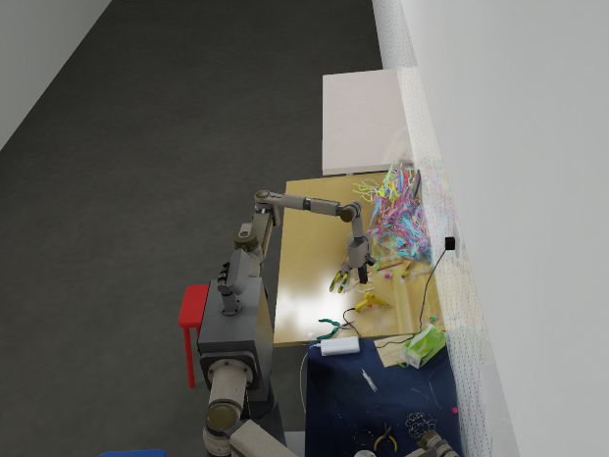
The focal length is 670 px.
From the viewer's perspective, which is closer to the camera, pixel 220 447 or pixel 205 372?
pixel 220 447

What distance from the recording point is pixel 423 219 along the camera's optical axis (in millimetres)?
3188

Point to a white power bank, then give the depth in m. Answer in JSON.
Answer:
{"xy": [336, 344], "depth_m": 2.674}

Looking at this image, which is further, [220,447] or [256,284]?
[256,284]

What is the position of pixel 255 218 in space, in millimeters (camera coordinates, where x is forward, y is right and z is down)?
(2570, -187, -39)

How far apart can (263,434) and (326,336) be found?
108.9cm

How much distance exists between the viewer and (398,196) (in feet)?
11.06

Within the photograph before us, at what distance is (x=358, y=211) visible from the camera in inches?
97.21

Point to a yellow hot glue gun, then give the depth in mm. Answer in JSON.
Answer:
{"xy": [377, 299], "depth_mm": 2799}

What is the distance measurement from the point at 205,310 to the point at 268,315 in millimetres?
249

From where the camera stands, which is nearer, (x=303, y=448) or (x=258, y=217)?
(x=258, y=217)

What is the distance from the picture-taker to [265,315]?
6.966ft

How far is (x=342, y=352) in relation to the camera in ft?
8.72

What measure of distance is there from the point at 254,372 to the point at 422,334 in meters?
0.89

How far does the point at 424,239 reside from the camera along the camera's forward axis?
3.07m

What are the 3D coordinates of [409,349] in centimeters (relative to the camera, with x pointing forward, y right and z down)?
(256.8, 40.1, 46.3)

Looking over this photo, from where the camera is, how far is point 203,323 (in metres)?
1.97

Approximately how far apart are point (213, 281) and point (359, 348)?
2.627 feet

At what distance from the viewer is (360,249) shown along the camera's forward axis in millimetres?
2515
